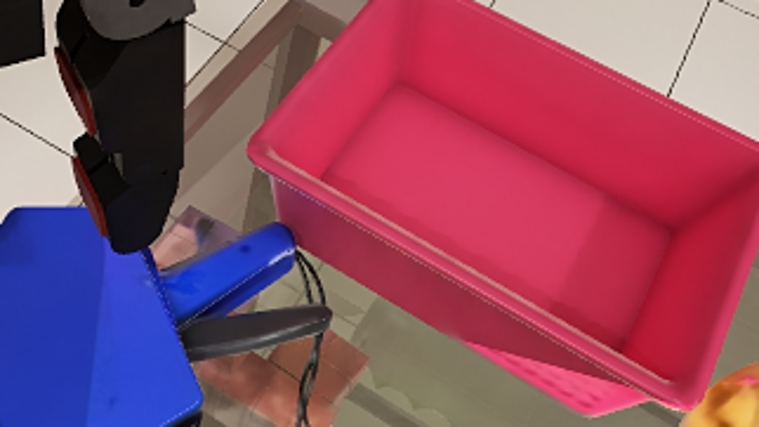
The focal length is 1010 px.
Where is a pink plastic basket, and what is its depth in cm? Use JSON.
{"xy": [477, 227], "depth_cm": 62.1}
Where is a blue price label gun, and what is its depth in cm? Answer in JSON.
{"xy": [109, 347], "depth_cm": 50.1}
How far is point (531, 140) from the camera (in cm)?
65.7
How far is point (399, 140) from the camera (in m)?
0.657
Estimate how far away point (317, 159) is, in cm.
61.6
